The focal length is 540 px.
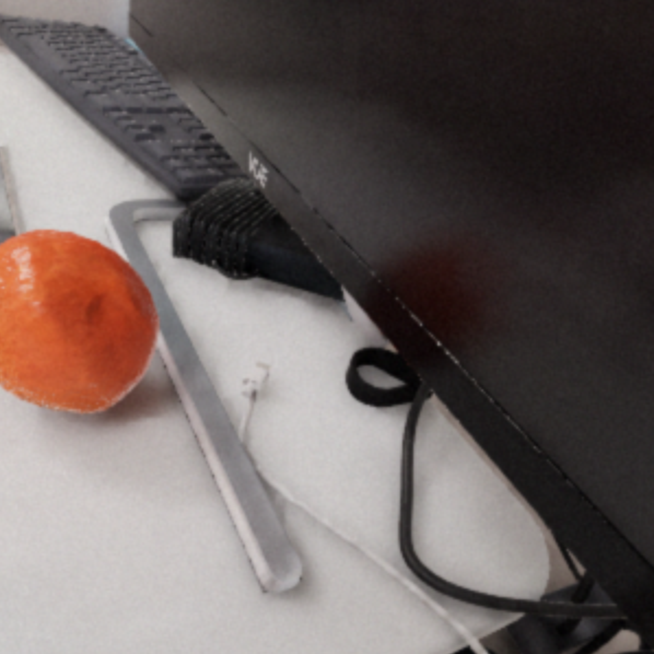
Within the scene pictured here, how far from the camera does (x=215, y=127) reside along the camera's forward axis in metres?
0.343

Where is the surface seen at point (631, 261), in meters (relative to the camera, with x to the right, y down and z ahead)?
(0.066, -0.011, 0.128)

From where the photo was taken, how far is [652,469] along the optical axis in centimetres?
12.0

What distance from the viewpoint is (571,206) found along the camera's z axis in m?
0.141

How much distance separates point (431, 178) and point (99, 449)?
0.568 ft

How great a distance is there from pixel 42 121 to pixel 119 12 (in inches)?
18.90

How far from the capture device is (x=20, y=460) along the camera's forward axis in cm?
22.0

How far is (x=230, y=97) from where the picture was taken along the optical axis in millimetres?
323

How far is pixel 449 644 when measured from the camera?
0.191 metres

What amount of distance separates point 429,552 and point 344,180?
15.8 centimetres

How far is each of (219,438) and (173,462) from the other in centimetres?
2.3

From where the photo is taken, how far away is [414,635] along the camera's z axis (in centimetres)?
18.9

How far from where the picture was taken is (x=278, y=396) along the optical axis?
29.2cm

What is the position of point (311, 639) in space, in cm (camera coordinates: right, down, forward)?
(-0.6, 11.8, 17.9)

